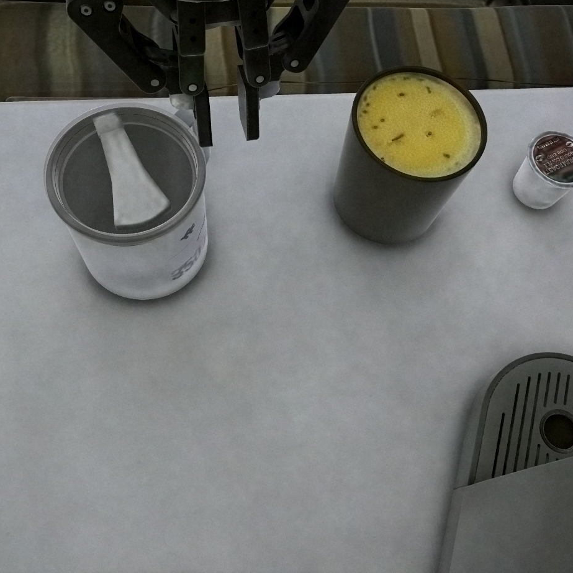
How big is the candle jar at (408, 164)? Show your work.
True size ≈ 12.6 cm
Edges: (389, 244), (433, 68)
Size in pixels = sqrt((433 - 389)^2 + (244 - 68)^2) = 181 px
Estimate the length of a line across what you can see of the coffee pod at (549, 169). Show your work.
True size ≈ 4.8 cm
Edges: (530, 140), (565, 193)
Size in pixels = sqrt((565 - 530)^2 + (193 - 140)^2) = 64 px
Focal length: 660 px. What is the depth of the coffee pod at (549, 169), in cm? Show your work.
Distance = focal length * true size / size in pixels = 660 * 4.8 / 64 = 49.5 cm
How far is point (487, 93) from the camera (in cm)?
56.7
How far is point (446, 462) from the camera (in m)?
0.44
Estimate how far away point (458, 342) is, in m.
0.48
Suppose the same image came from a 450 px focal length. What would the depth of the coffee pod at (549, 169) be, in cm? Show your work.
Distance = focal length * true size / size in pixels = 450 * 4.8 / 64 = 33.8 cm
